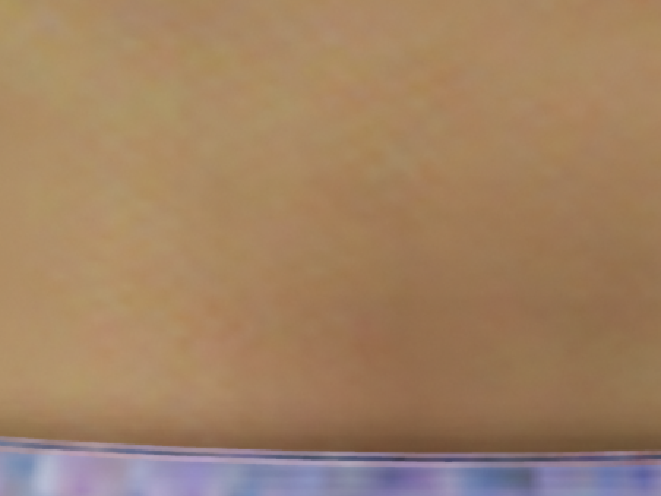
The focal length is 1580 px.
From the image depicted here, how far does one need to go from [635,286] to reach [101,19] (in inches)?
1.28

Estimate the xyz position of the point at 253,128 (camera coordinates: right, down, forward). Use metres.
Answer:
(-0.004, -0.006, 0.085)

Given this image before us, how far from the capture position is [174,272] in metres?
0.09

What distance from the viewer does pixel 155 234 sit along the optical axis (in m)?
0.09

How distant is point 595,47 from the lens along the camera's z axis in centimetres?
8.3

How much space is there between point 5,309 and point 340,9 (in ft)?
0.08

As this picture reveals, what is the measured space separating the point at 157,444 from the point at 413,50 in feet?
0.09

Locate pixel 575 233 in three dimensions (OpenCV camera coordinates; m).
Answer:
(0.013, -0.001, 0.086)

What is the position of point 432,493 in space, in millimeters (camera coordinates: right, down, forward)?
(5, 11, 72)

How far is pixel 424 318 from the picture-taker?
8.8 centimetres

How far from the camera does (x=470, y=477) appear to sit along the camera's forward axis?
72 mm

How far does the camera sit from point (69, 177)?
3.41 inches

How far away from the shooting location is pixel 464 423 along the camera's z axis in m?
0.09

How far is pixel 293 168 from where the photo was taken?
86 mm

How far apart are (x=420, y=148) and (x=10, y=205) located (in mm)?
23

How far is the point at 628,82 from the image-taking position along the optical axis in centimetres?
8.4
